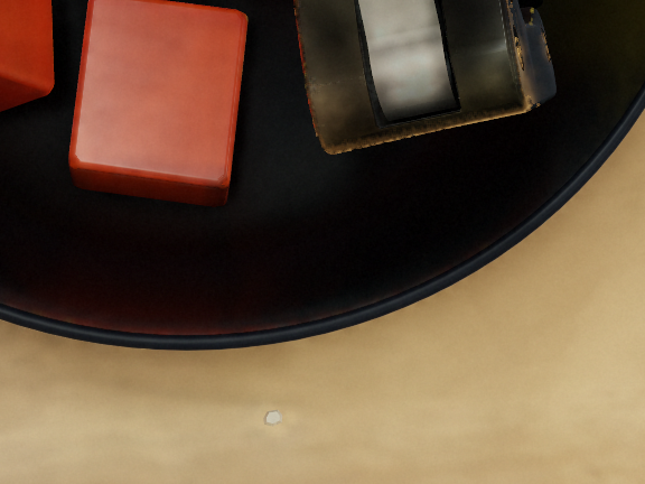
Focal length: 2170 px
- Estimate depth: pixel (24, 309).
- 12.9 in.
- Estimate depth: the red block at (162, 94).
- 14.9 in.
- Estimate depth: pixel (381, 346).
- 15.6 in.
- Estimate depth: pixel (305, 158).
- 15.6 in.
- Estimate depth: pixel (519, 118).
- 15.1 in.
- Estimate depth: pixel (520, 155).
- 14.8 in.
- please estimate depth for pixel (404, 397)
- 15.5 in.
